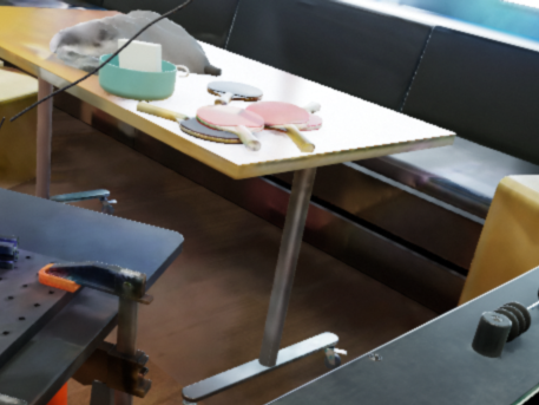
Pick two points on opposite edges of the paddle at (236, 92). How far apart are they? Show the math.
Actual size ≈ 14.2 cm
Opposite edges: (208, 92), (262, 92)
Apparent size = 262 - 208 = 54 px
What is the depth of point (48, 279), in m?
0.651
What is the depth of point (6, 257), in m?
0.671
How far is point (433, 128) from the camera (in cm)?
181.1
